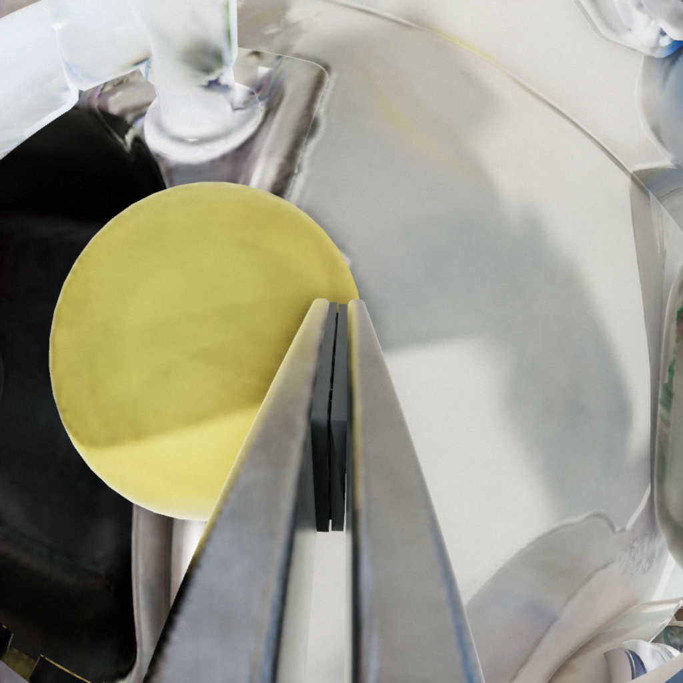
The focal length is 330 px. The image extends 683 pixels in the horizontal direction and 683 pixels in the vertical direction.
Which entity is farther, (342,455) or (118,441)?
(118,441)

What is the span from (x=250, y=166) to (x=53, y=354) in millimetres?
88

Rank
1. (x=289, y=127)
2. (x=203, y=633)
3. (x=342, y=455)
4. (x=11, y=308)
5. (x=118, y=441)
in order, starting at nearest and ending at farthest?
(x=203, y=633)
(x=342, y=455)
(x=118, y=441)
(x=289, y=127)
(x=11, y=308)

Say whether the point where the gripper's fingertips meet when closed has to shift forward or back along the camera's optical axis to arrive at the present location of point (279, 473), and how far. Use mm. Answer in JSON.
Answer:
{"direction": "back", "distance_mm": 60}

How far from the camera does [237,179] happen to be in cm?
10.7

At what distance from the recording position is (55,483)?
0.172m

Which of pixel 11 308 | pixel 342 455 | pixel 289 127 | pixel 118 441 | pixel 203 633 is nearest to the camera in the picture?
pixel 203 633

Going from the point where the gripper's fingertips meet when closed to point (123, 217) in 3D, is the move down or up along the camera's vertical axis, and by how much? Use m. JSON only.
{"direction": "up", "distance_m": 0.035}

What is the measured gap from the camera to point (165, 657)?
0.012 metres

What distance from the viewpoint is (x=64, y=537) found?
0.166m

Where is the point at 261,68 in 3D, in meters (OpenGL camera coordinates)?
(-0.033, 0.113, -0.103)

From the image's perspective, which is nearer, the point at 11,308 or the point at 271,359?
the point at 271,359

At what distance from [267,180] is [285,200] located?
1.0 centimetres

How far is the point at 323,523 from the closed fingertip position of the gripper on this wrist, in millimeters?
51

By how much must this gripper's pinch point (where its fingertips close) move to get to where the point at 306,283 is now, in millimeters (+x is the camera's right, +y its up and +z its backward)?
(-9, 18, -3)

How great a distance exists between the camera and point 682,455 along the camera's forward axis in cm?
11.7

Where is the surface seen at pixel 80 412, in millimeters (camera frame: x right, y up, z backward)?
(-65, -18, -64)

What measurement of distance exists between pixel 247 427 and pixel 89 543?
23.6 centimetres

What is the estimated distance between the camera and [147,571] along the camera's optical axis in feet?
0.279

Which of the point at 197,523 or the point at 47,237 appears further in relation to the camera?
the point at 47,237

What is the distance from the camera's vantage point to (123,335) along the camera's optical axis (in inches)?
2.76

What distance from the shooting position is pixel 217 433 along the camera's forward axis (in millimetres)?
78

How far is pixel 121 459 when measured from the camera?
0.067 m

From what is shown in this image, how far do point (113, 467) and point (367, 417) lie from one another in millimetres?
71

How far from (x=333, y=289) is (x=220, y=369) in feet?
0.129

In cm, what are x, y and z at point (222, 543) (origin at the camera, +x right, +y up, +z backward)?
(-0.9, -1.6, -2.2)

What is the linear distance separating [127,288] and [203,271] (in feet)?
0.068
